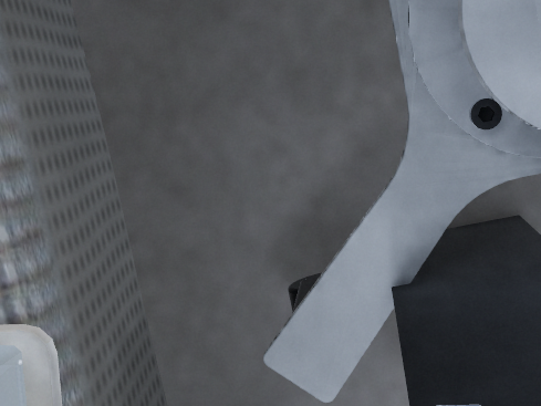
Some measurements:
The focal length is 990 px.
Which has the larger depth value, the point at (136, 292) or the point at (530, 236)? the point at (530, 236)
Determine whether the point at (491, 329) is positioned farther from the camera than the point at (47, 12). yes
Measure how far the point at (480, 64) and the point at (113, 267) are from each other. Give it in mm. around 316 millimeters
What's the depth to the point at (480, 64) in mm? around 614 millimeters
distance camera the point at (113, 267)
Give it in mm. around 391 millimeters
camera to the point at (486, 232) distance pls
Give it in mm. around 943 millimeters
